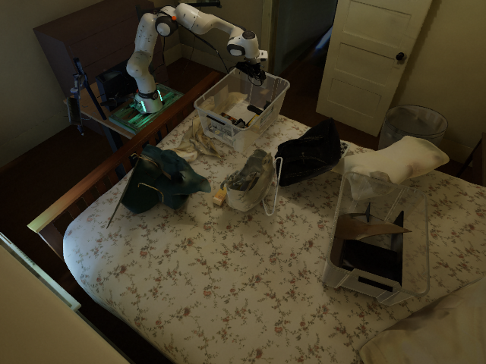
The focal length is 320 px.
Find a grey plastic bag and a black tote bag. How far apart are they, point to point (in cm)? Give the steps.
Grey plastic bag: at (251, 191), depth: about 165.9 cm
Black tote bag: at (319, 152), depth: about 187.1 cm
Gap across the image: about 45.3 cm
Depth gap = 187.1 - 165.9 = 21.2 cm
Straight-line distance = sqrt(gap across the image^2 + depth gap^2) = sqrt(45.3^2 + 21.2^2) = 50.0 cm
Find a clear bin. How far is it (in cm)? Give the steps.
Location: (416, 262)
Edge pixels: (373, 296), (395, 183)
Apparent span = sqrt((395 - 373)^2 + (296 - 183)^2) = 115 px
Physical span: about 53.5 cm
Distance = focal length * physical span / apparent span = 320 * 53.5 / 115 = 148.9 cm
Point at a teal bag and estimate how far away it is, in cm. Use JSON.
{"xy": [159, 164], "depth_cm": 160.1}
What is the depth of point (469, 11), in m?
2.339
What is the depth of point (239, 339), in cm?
135.4
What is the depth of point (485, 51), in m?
2.430
